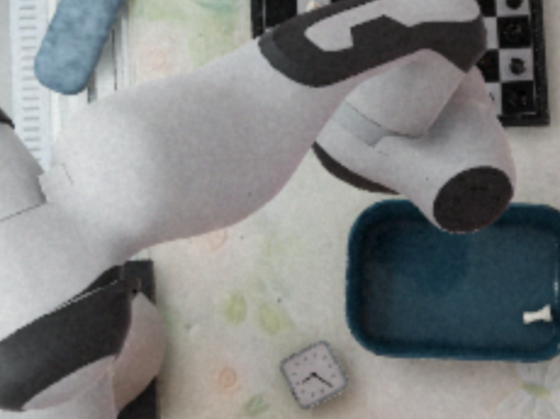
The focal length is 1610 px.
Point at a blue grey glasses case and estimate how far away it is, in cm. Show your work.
Location: (81, 25)
Opposite edges: (56, 8), (111, 32)
Apparent size = sqrt((111 - 56)^2 + (32 - 8)^2) = 60 px
True size: about 6.3 cm
Depth = focal length * true size / apparent size = 1610 * 6.3 / 60 = 169.1 cm
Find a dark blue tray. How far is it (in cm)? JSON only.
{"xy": [536, 249], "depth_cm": 171.2}
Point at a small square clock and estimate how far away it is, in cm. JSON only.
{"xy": [315, 378], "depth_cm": 167.8}
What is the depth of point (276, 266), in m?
1.711
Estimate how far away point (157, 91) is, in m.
1.039
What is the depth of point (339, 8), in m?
1.181
